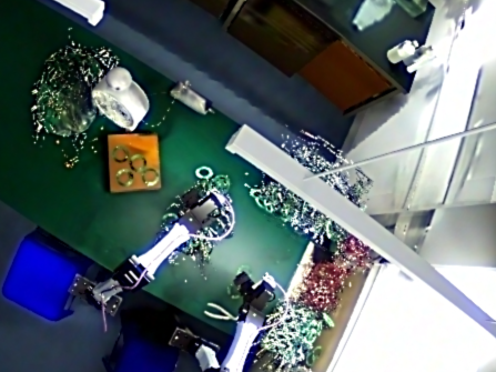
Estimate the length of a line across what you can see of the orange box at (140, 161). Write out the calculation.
Physical size ~ 19.5 cm
Edges: (108, 163), (158, 161)
Size in pixels = sqrt((158 - 108)**2 + (163 - 161)**2) = 50 px
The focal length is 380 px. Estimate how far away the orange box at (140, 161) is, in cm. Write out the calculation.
Distance from the camera = focal length * physical size / size in pixels = 380 * 19.5 / 50 = 148.2 cm
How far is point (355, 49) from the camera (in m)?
2.01
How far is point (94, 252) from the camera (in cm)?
138.7
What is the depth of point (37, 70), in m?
1.33
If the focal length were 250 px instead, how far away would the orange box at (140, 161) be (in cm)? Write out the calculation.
Distance from the camera = focal length * physical size / size in pixels = 250 * 19.5 / 50 = 97.5 cm
